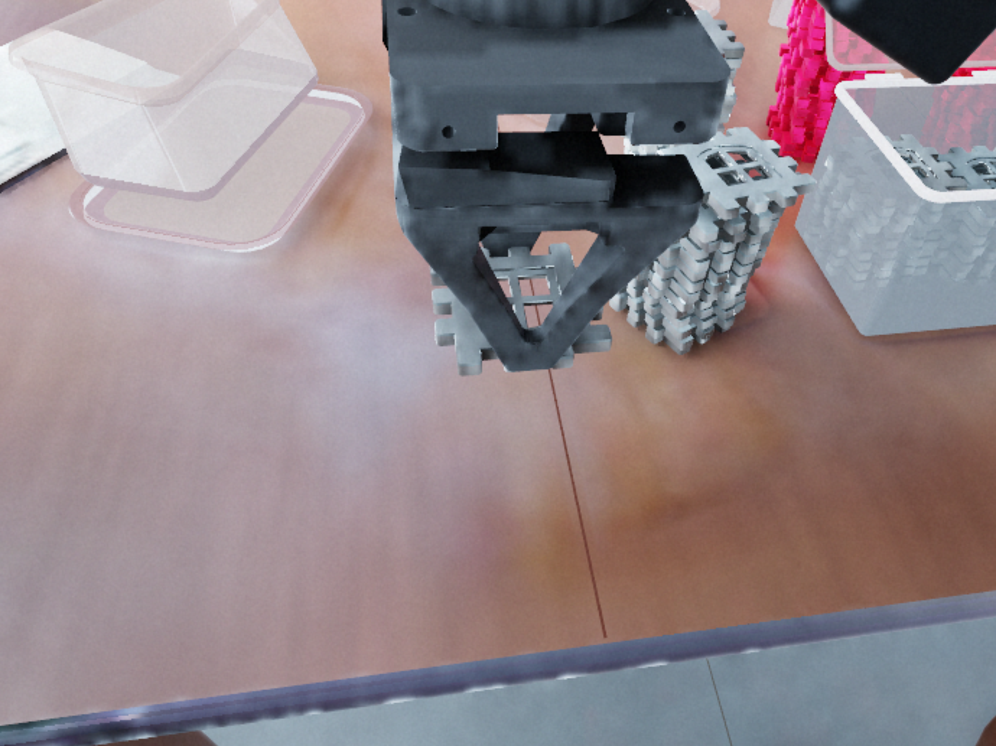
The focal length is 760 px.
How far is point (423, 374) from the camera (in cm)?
35.5
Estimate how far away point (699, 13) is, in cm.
42.9
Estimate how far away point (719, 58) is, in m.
0.15
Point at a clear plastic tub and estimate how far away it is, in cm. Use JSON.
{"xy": [158, 61], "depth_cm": 48.1}
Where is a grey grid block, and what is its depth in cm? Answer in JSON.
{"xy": [783, 172], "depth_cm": 32.6}
